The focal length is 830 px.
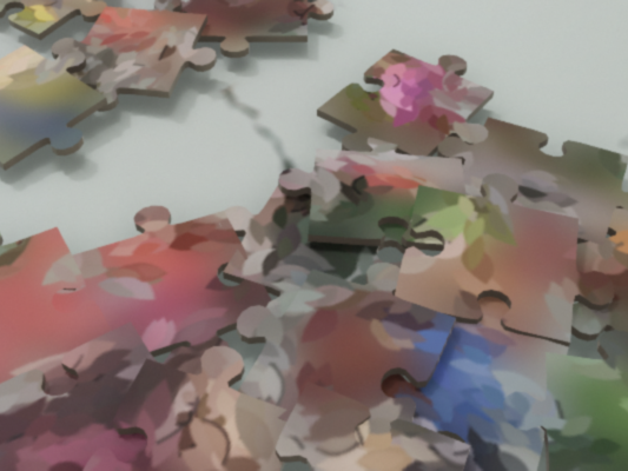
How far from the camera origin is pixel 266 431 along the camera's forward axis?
134mm

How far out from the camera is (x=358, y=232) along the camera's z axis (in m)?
0.164

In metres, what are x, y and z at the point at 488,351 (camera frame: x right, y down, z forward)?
(0.031, 0.021, 0.148)

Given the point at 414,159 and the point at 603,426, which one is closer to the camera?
the point at 603,426

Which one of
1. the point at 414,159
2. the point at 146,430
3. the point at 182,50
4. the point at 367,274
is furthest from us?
the point at 182,50

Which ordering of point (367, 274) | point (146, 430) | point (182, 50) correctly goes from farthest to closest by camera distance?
point (182, 50), point (367, 274), point (146, 430)

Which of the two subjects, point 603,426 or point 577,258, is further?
point 577,258

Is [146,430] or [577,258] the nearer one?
[146,430]

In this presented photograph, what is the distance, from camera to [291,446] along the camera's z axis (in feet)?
0.430

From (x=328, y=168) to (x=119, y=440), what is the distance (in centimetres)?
7.4

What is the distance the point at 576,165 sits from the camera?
183 millimetres

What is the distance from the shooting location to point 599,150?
18.7cm

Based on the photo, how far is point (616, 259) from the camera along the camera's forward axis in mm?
164

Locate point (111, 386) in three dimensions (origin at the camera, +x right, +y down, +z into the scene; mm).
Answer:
(-34, 26, 140)

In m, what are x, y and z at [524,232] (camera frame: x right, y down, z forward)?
(0.041, -0.001, 0.163)

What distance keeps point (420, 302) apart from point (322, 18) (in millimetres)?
103

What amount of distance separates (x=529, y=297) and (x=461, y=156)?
0.043 m

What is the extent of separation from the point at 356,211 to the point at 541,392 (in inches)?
2.01

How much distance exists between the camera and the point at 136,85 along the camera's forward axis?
20.0cm

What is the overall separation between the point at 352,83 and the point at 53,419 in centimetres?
10.9

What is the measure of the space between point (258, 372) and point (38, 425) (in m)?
0.037

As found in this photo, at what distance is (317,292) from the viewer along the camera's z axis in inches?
6.07

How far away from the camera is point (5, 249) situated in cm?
16.3
